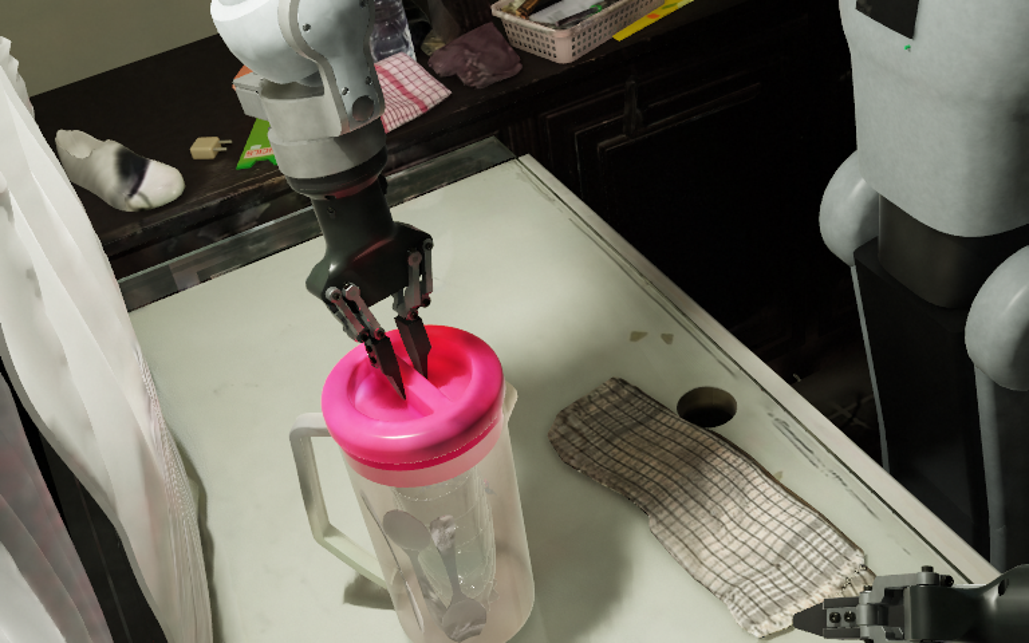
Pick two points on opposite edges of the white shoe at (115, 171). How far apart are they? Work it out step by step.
True size: about 7.5 cm
Endpoints: (103, 199), (126, 147)
Apparent size = sqrt((126 - 103)^2 + (199 - 147)^2) = 57 px
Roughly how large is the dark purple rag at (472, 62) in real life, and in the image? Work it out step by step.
True size: about 10.4 cm
Endpoints: (443, 77), (508, 44)
Apparent size = sqrt((508 - 443)^2 + (77 - 44)^2) = 73 px
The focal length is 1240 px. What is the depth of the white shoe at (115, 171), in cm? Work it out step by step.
Distance from the camera = focal length * true size / apparent size = 1240 * 7.5 / 57 = 163.2 cm
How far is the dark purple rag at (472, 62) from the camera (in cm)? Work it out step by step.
Distance from the camera = focal length * true size / apparent size = 1240 * 10.4 / 73 = 176.7 cm
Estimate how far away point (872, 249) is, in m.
1.22
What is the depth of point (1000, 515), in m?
1.26
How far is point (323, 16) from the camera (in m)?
0.72
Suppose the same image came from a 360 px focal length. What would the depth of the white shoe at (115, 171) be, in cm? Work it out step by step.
Distance from the camera = focal length * true size / apparent size = 360 * 7.5 / 57 = 47.4 cm
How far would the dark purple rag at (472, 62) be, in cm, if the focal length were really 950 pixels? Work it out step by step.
Distance from the camera = focal length * true size / apparent size = 950 * 10.4 / 73 = 135.3 cm
